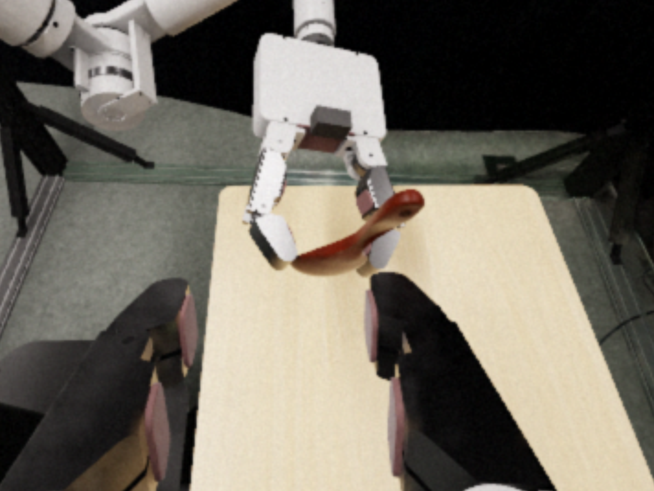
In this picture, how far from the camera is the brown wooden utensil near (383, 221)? around 0.30 m
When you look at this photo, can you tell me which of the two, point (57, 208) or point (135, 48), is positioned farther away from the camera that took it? point (57, 208)
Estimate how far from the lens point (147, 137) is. around 1.59 m
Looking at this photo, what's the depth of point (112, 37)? around 0.54 m
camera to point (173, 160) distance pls around 1.54 m
